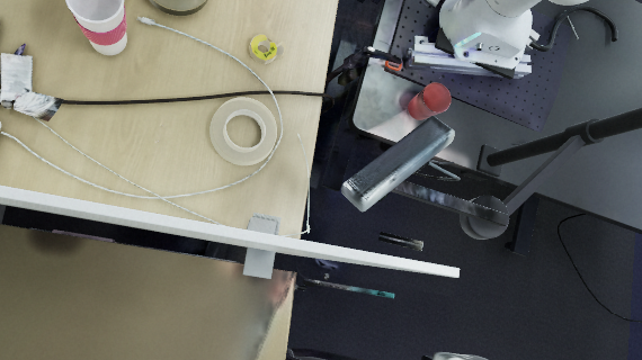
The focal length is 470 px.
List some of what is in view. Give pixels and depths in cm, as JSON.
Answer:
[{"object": "white cup", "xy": [103, 8], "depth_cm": 86.5}]

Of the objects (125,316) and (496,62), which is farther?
(496,62)

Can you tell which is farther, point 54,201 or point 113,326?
point 113,326

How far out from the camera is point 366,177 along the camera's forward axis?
636 mm

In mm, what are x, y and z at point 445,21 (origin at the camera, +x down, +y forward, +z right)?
(-349, 1097, 274)

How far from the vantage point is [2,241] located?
81.0 cm

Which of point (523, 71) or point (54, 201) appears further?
point (523, 71)

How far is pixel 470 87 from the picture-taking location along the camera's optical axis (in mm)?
1176

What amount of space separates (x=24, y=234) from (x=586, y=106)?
1.323m

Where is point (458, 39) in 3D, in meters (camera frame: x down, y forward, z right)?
(-0.306, 1.085, 0.301)

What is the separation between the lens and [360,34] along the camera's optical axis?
200.9cm

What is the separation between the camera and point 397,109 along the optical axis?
44.11 inches

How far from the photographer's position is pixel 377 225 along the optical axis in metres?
1.908

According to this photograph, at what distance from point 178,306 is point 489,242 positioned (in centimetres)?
151.9

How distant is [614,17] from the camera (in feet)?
4.395

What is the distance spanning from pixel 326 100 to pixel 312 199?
0.404 meters

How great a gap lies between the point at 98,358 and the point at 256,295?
1.013 ft

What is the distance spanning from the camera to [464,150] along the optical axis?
3.784 ft
